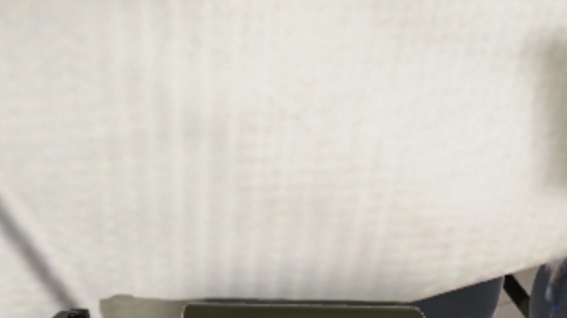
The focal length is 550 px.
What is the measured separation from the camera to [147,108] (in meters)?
0.08

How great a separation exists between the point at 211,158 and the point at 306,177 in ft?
0.05

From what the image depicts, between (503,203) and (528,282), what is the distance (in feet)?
5.56

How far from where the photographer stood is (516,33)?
82 millimetres

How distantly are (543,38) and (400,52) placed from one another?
20 millimetres

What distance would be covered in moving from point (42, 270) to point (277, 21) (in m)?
0.06

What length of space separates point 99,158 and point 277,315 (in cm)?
4.1

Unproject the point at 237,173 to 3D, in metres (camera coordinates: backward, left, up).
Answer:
(-0.091, 0.008, -0.002)

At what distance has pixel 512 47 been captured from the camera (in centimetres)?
8.3

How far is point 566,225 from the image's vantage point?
0.10m

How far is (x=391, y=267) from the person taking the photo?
0.10m

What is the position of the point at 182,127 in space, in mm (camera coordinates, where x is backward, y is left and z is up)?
(-86, 16, 5)

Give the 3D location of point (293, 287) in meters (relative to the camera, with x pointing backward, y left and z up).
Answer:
(-0.103, -0.001, -0.024)

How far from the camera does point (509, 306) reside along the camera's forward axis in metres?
1.67

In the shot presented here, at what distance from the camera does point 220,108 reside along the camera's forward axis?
0.09 metres

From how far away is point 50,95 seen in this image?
82 millimetres

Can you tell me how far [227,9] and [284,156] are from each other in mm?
25

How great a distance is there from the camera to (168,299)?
0.338ft
